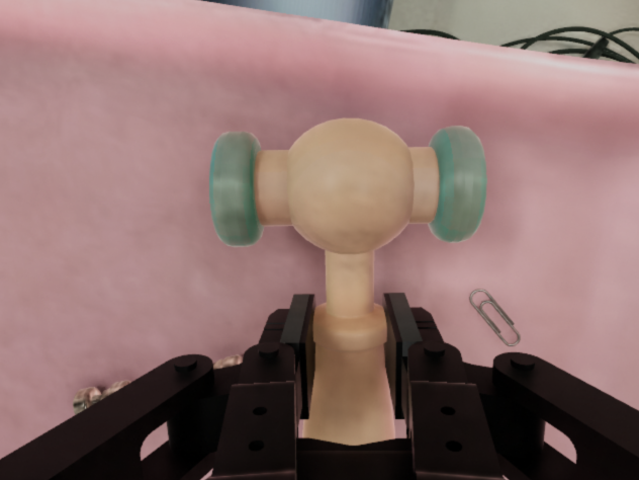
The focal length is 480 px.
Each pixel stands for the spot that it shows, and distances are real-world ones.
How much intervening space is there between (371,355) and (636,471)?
7.6cm

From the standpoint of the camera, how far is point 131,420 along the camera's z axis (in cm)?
9.0

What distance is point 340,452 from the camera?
82 millimetres

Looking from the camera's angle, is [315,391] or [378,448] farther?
[315,391]

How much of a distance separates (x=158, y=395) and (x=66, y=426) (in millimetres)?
17

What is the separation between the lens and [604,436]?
0.268 feet

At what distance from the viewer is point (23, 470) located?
0.078m

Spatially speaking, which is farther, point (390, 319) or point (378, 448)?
point (390, 319)

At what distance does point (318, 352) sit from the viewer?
149 mm

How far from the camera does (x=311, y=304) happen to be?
14.4 centimetres

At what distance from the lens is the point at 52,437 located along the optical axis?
0.086 meters

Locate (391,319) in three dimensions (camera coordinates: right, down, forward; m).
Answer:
(0.020, 0.022, 0.132)

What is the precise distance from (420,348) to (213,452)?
5.3cm

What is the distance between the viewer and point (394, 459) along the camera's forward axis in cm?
7.9

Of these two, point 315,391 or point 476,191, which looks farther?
point 315,391

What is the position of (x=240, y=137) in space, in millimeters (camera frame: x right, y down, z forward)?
(-22, -28, 131)

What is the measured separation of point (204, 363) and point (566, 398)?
7.6cm
